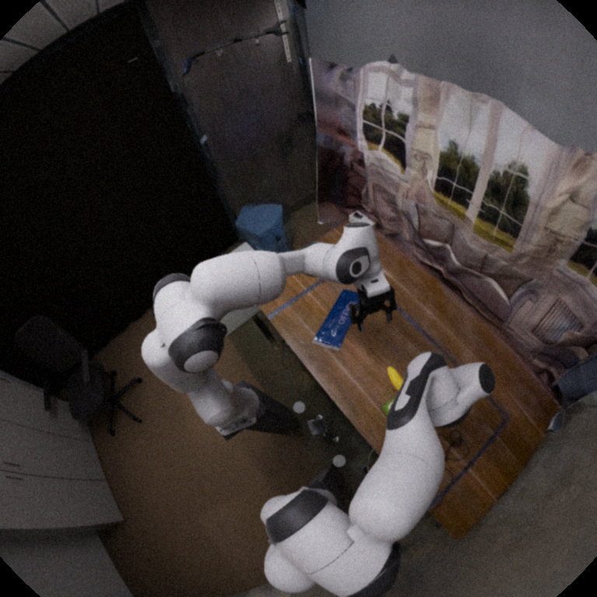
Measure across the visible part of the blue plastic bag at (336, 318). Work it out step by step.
Actual size ≈ 11.0 cm
Opposite edges: (328, 314), (350, 325)
Size in pixels = √((350 − 328)² + (325 − 314)²) = 25 px
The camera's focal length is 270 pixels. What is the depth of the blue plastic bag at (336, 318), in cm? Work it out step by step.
Distance = focal length × actual size ÷ size in pixels = 270 × 11.0 ÷ 25 = 118.8 cm
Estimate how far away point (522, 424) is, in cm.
76.4
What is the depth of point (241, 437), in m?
1.759
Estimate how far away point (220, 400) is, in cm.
67.8
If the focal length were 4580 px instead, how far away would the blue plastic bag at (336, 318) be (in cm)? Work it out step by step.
Distance = focal length × actual size ÷ size in pixels = 4580 × 11.0 ÷ 25 = 2015.2 cm
